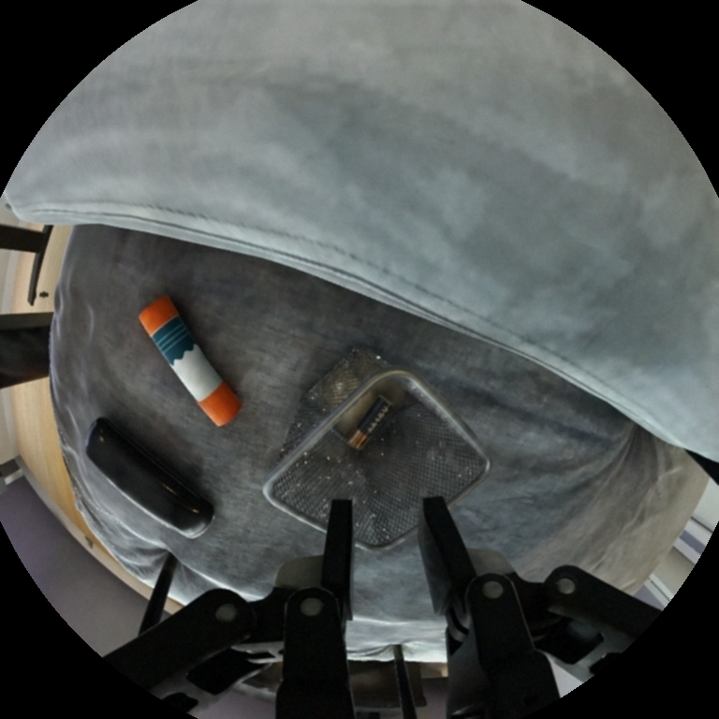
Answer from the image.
Compare the depth of the mesh stationery holder @ (x=344, y=411) and the small battery @ (x=371, y=425); which is closer to the camera?
a. the small battery
b. the mesh stationery holder
b
Tell me whether the spot at (x=439, y=237) is closer to the camera than the glue stick @ (x=186, y=357).
a. No
b. Yes
b
Calculate the distance from the small battery @ (x=371, y=425) to the black glasses case @ (x=189, y=506).
a. 0.194m
b. 0.309m
a
In this image, is the black glasses case @ (x=189, y=506) over 0.08m away from the camera?
a. No
b. Yes
b
